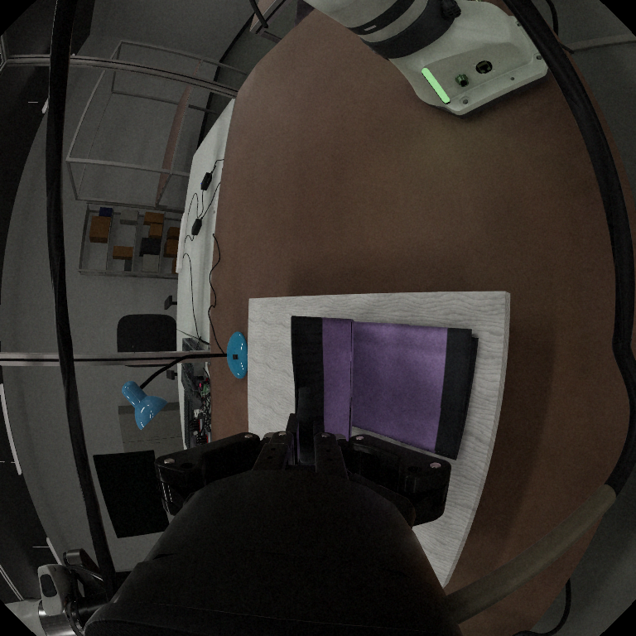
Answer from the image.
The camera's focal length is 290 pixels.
How far is the purple cloth located at (x=383, y=369) from where the picture was taken?

31.5 cm

How far do you reckon the purple cloth located at (x=383, y=369) is from point (x=561, y=368)?

20.5 cm

Point (x=401, y=408) closer than 45 cm to the lens?

yes

